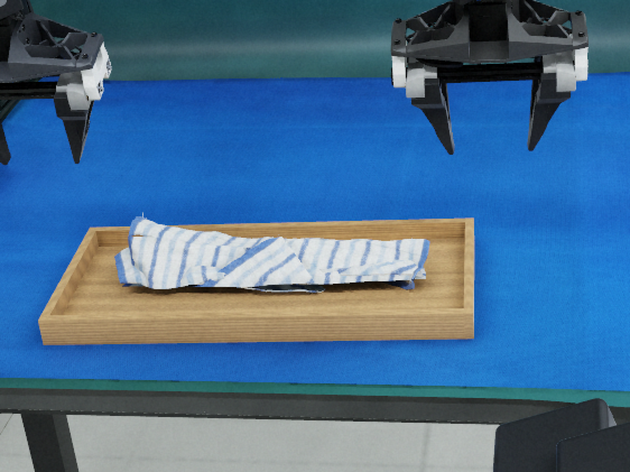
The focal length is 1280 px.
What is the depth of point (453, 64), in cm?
97.8
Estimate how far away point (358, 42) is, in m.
1.623
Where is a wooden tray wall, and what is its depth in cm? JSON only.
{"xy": [447, 321], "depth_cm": 106.2}
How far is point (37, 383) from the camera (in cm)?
105.9
